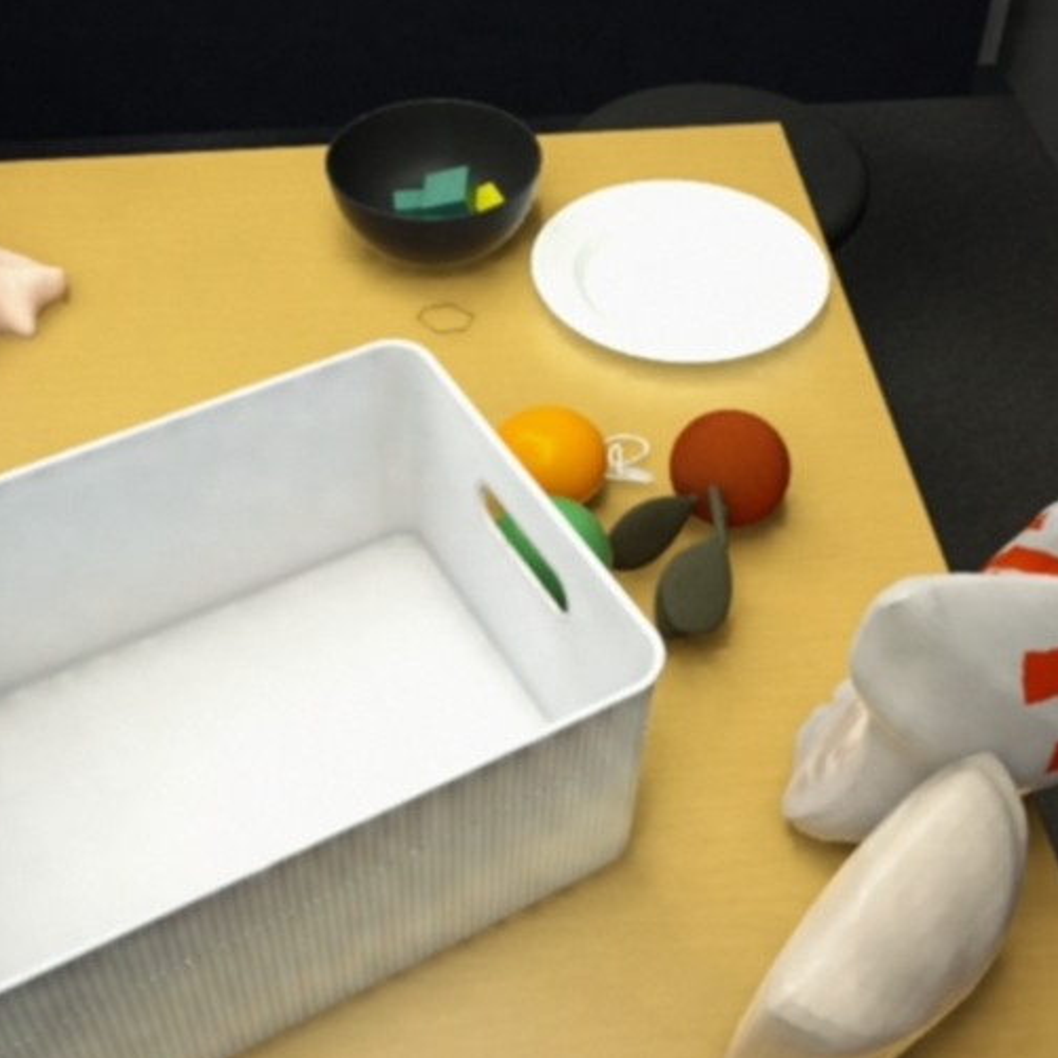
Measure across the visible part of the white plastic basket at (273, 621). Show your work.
Real size: about 32.3 cm
Opposite edges: (117, 432), (323, 1011)
Apparent size = sqrt((323 - 117)^2 + (1011 - 432)^2) = 615 px
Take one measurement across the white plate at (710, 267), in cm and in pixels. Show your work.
Real size: about 22.4 cm
Opposite edges: (532, 271), (827, 271)
Apparent size = 827 - 532 = 295 px
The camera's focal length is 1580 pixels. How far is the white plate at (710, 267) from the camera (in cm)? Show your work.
Depth = focal length * real size / apparent size = 1580 * 22.4 / 295 = 120.0 cm
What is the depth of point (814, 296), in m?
1.174
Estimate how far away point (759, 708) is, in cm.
92.0
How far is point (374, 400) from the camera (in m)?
0.944
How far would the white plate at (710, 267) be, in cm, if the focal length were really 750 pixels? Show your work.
Depth = focal length * real size / apparent size = 750 * 22.4 / 295 = 56.9 cm
